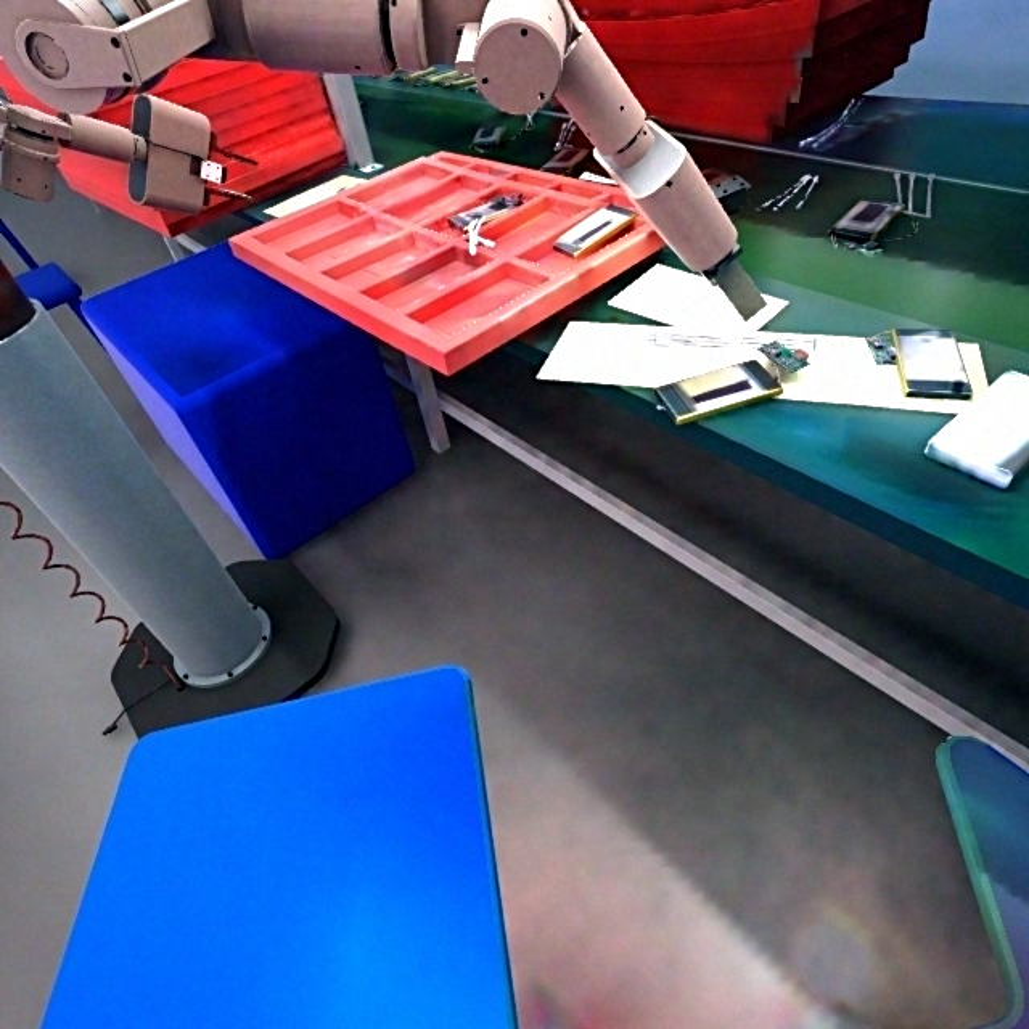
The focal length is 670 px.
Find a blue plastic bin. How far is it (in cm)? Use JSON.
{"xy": [317, 385], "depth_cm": 148.4}
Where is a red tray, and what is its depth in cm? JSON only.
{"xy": [446, 295], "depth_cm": 81.1}
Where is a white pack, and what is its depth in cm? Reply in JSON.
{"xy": [971, 446], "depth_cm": 55.5}
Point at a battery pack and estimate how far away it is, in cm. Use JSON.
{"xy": [584, 237], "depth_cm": 87.7}
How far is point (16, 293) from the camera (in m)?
0.898
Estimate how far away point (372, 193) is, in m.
1.138
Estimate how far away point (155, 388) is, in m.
1.396
